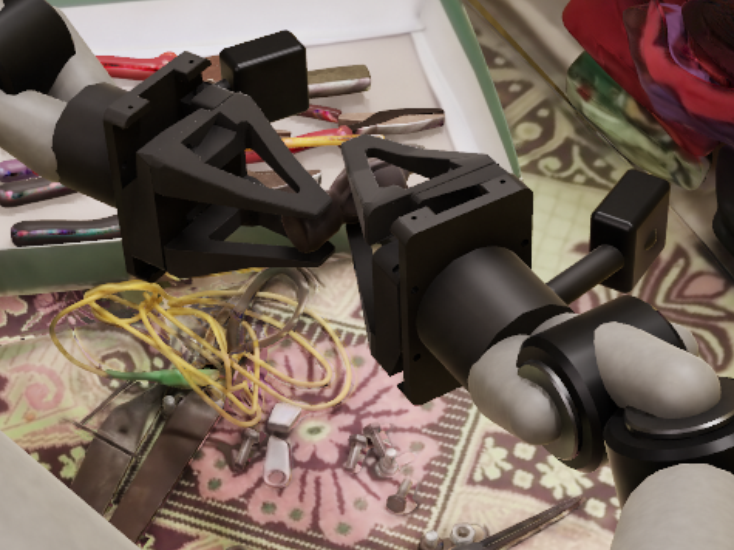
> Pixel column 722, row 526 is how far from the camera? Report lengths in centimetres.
57.4
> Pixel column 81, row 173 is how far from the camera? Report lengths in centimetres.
86.9
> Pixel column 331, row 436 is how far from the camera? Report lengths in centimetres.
103.3
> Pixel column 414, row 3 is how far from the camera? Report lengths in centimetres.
128.3
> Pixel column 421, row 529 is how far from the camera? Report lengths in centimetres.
99.0
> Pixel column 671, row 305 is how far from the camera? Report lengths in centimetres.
111.8
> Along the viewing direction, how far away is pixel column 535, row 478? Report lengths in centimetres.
101.9
